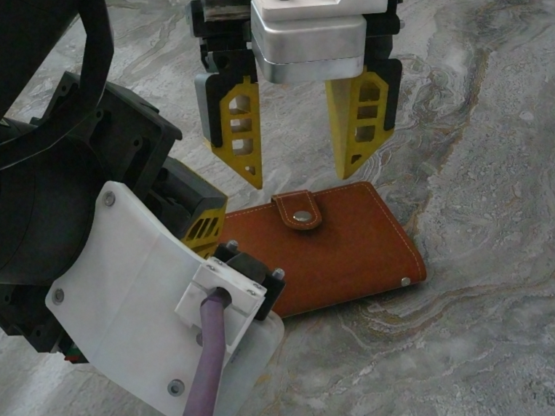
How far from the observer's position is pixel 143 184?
0.26 m

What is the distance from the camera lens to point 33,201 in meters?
0.24

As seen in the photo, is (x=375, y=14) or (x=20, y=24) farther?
(x=375, y=14)

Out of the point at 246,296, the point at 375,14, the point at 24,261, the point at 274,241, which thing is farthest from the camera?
the point at 274,241

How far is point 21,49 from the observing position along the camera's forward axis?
0.18 meters

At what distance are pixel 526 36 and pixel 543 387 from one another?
0.34 m

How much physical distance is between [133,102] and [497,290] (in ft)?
0.80

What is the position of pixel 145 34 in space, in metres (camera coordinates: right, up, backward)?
(-0.107, 0.140, -0.611)

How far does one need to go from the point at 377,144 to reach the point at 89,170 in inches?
7.14

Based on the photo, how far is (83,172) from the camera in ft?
0.85

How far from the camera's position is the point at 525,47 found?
60.4 cm

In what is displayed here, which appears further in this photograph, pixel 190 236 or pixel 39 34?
pixel 190 236

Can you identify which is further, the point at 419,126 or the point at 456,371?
the point at 419,126

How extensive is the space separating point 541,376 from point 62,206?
0.827 ft

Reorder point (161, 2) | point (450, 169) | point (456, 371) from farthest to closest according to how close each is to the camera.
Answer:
point (161, 2)
point (450, 169)
point (456, 371)

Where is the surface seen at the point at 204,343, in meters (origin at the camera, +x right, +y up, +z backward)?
(-0.020, -0.036, -0.202)

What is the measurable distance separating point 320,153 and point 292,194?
0.231 feet

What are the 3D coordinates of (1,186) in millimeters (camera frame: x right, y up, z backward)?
(-83, 6, -227)

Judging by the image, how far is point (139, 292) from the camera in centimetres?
24.6

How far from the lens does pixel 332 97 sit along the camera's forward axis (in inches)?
16.31

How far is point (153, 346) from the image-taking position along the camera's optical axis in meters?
0.25

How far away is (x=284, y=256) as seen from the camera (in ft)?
1.32

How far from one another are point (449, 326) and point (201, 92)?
0.18 m
